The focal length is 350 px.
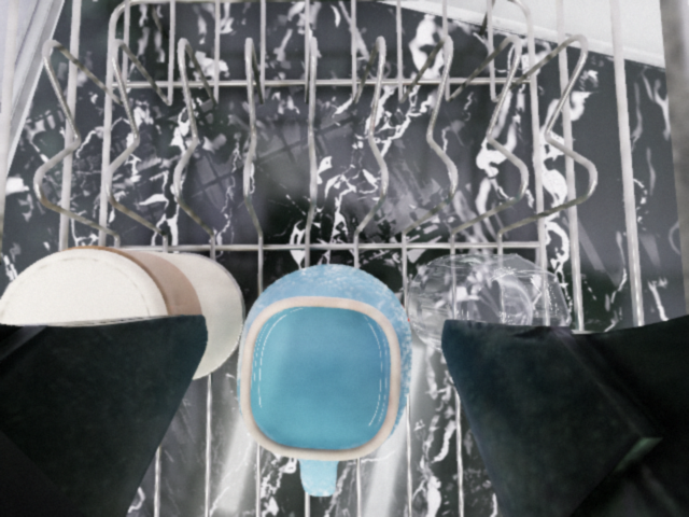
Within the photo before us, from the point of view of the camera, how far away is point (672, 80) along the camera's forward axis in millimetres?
143

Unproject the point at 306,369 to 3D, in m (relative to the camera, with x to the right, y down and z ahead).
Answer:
(-0.012, 0.036, 0.112)

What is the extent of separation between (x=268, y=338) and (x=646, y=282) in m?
0.273

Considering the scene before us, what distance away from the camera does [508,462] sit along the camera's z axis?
0.257 ft

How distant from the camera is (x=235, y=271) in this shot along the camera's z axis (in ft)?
0.813

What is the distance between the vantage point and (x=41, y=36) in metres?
0.306

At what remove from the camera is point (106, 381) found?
7.3 cm

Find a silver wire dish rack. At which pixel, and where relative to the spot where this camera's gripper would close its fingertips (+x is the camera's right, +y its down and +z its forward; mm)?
(312,59), offset (-6, -108, 39)

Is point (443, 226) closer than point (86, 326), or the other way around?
point (86, 326)

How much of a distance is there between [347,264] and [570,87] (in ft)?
0.519

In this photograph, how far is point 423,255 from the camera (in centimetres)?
24.8

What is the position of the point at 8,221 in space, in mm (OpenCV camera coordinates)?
(-243, -27, 251)

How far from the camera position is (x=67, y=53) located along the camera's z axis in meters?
0.169

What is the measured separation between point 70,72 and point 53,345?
216 millimetres

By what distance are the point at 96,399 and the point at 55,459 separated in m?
0.012

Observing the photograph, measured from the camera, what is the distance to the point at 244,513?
23.5cm

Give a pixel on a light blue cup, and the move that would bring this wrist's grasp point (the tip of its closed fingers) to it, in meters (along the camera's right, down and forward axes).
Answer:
[326, 381], offset (0.003, 0.020, -0.005)

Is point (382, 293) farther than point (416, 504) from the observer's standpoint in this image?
No
